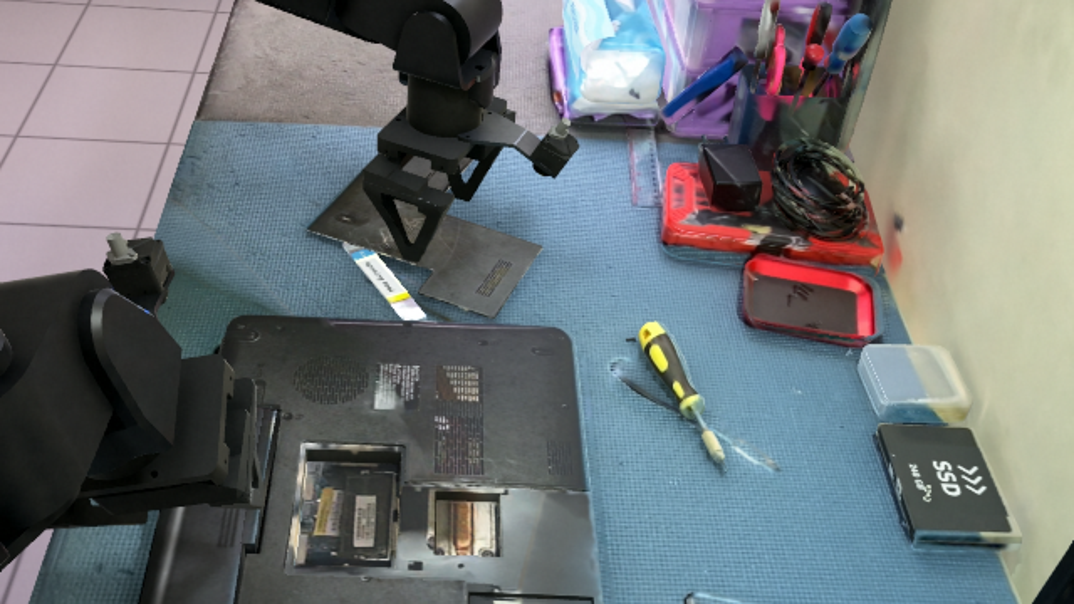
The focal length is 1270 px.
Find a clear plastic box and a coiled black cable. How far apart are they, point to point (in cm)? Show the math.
Clear plastic box: at (932, 374), depth ≈ 92.6 cm
Coiled black cable: at (833, 200), depth ≈ 101.3 cm
Offset in the image plane ≈ 14.4 cm
Depth offset = 101.3 - 92.6 = 8.7 cm
Distance = sqrt(offset in the image plane^2 + depth offset^2) = sqrt(14.4^2 + 8.7^2) = 16.8 cm
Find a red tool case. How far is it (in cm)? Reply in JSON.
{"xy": [744, 232], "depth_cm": 104.1}
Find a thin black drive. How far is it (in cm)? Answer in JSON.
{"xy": [930, 455], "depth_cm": 86.2}
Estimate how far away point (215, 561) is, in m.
0.723
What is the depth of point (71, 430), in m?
0.507
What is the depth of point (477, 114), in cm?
94.3
